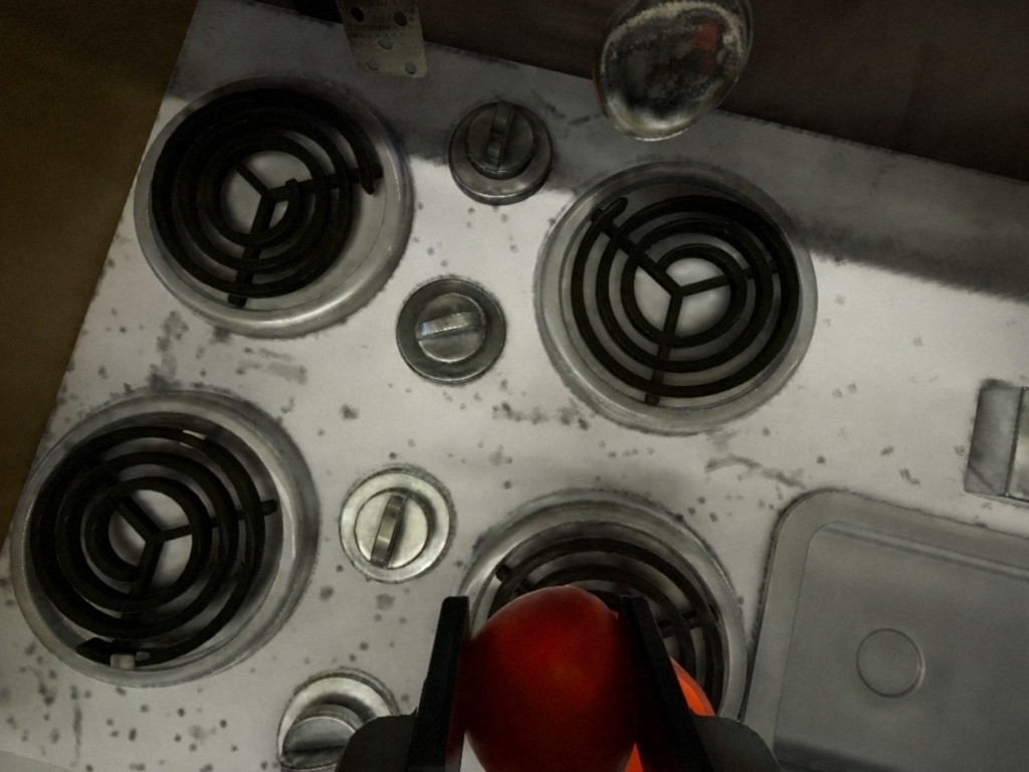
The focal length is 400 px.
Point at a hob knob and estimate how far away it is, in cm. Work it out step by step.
Position in the image: (396, 530)
Endpoints: (356, 546), (429, 509)
Span in pixels = √((429 − 356)² + (546 − 509)²) = 82 px
Actual span ≈ 3.5 cm
Depth = focal length × actual span / span in pixels = 400 × 3.5 / 82 = 17.1 cm
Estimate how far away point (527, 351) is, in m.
0.196
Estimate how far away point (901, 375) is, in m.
0.194
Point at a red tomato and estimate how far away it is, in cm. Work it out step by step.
Position in the image: (529, 671)
Endpoints: (465, 679), (632, 679)
Span in pixels = 632 − 465 = 167 px
Actual span ≈ 3.7 cm
Depth = focal length × actual span / span in pixels = 400 × 3.7 / 167 = 8.9 cm
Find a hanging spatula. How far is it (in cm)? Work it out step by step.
Position in the image: (388, 62)
Endpoints: (347, 38), (423, 38)
Span in pixels = 423 − 347 = 76 px
Actual span ≈ 2.7 cm
Depth = focal length × actual span / span in pixels = 400 × 2.7 / 76 = 14.2 cm
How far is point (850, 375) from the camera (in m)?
0.194
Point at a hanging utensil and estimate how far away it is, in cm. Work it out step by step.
Position in the image: (643, 50)
Endpoints: (592, 70), (742, 70)
Span in pixels = 742 − 592 = 150 px
Actual span ≈ 4.7 cm
Depth = focal length × actual span / span in pixels = 400 × 4.7 / 150 = 12.5 cm
